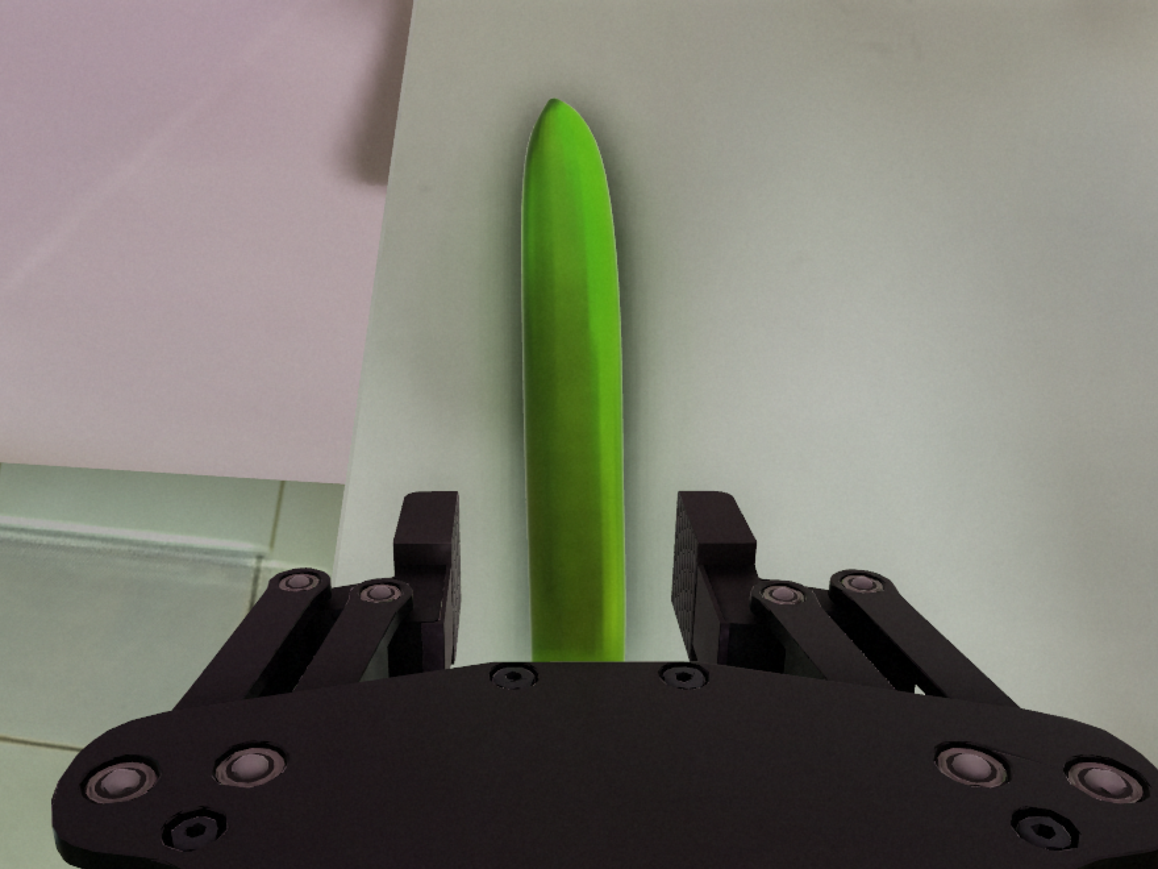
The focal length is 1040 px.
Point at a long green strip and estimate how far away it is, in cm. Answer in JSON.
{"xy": [588, 389], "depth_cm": 19.3}
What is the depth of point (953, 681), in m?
0.105
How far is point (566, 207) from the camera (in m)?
0.199
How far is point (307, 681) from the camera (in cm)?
10.5
